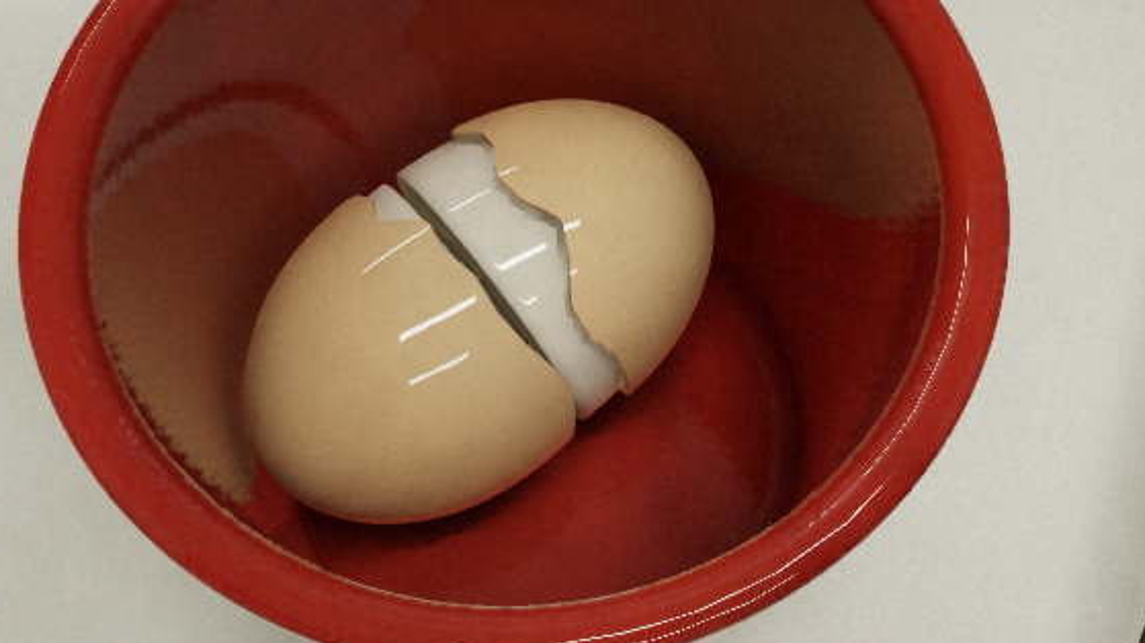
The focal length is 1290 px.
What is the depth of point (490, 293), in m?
0.165
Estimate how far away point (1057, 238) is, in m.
0.209
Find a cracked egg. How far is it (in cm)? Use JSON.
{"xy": [414, 394], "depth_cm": 15.4}
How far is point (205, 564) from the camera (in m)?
0.107
